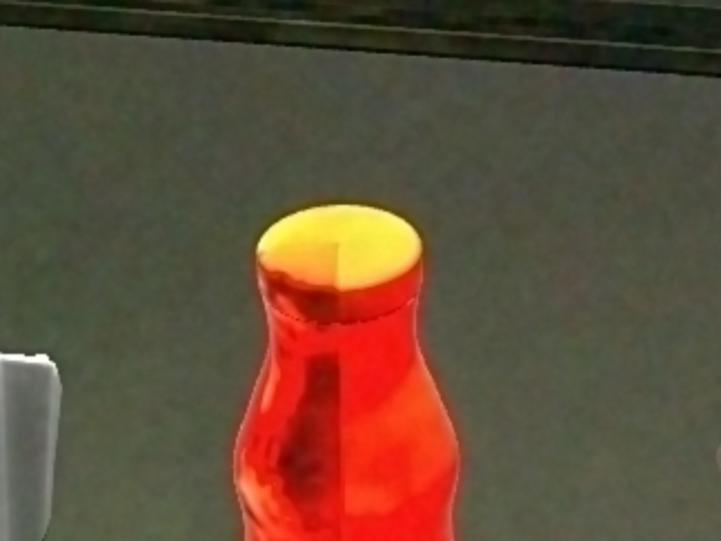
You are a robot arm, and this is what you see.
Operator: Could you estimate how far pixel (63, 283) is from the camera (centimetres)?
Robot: 32.8 cm
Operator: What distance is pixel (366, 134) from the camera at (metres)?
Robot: 0.385 m
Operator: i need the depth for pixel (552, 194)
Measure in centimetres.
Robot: 35.6 cm
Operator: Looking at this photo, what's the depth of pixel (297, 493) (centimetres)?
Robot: 19.4 cm
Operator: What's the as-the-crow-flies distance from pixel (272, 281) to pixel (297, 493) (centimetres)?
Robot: 2.8 cm
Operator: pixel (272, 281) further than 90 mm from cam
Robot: yes
